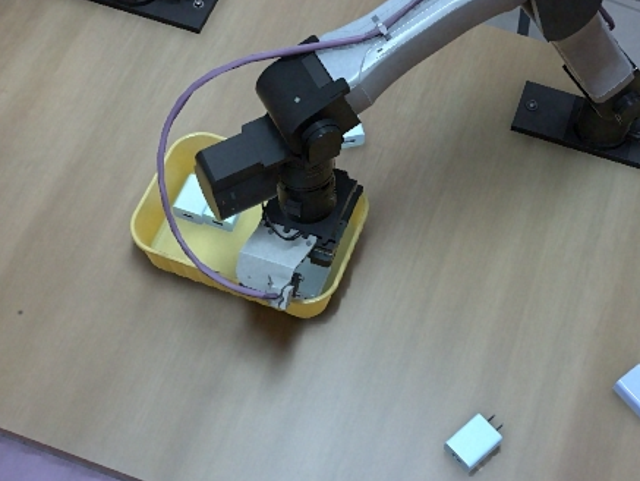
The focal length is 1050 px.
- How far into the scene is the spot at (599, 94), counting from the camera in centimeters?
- about 112.1 centimeters
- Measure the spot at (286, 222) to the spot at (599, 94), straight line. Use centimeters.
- about 37.1 centimeters
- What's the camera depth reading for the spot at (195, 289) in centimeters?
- about 117.2 centimeters
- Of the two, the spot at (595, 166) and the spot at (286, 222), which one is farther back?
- the spot at (595, 166)
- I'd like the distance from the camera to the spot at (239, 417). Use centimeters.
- about 109.9 centimeters
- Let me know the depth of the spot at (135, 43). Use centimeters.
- about 134.2 centimeters
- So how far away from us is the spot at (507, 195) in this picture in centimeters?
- about 123.4 centimeters
